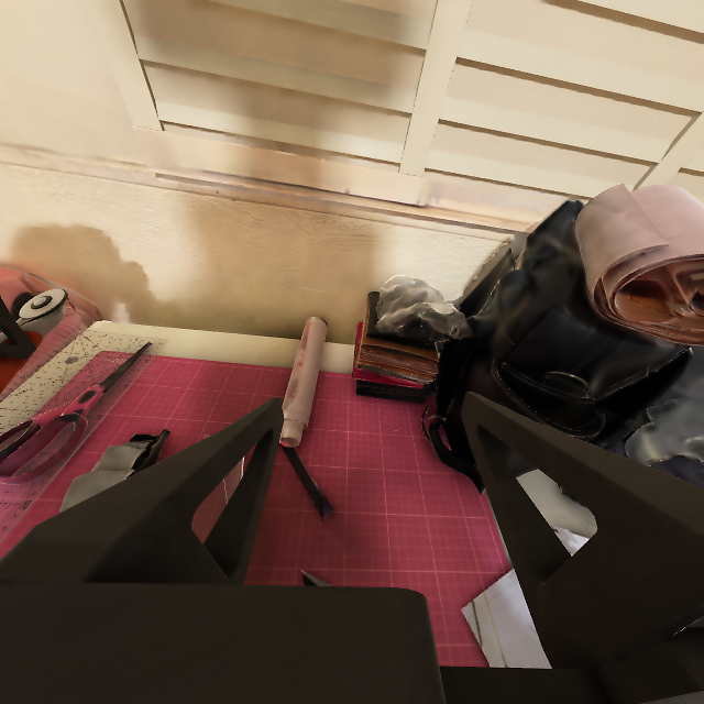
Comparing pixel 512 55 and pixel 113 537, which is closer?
pixel 113 537

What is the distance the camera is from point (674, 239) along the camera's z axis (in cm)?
14.3

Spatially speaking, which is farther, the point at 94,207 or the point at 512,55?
the point at 94,207

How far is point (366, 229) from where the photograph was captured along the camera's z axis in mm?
361

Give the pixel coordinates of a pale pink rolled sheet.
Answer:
[305,376]

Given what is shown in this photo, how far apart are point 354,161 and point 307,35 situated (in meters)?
0.108

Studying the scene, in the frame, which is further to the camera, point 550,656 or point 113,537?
point 550,656

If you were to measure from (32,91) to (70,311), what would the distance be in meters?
0.324

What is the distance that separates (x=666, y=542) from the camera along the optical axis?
4.0cm

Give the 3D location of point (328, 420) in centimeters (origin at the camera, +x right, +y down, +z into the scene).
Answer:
(-3.6, 10.5, 35.5)

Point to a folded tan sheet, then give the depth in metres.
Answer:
(383, 348), 0.322 metres

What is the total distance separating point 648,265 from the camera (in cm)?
14.1

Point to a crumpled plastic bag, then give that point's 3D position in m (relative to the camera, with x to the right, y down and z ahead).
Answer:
(405, 306), at (0.074, -0.063, 0.323)

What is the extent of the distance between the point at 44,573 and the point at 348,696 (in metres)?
0.048

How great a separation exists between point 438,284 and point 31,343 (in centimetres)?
53.5

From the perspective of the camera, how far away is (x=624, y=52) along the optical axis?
23.7 centimetres

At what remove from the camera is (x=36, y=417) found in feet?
0.949

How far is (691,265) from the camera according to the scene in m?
0.148

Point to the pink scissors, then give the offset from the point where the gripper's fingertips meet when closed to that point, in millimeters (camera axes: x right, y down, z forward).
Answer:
[22, 449], offset (-373, 82, 144)

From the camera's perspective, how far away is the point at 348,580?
23.9 centimetres

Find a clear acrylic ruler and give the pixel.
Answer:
(46, 391)

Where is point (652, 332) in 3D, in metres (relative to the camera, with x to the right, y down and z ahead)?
(0.199, -0.013, 0.154)
